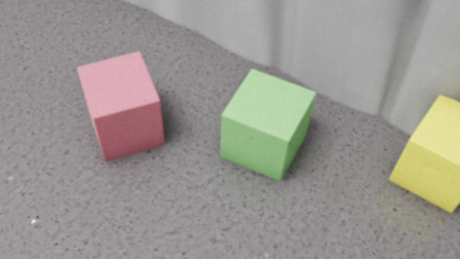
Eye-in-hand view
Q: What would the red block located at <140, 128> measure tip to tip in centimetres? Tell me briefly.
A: 7.6 centimetres end to end.
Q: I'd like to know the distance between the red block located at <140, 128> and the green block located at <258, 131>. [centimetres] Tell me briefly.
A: Approximately 9.3 centimetres.
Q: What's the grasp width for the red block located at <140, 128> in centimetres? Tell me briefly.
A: 5.2 centimetres
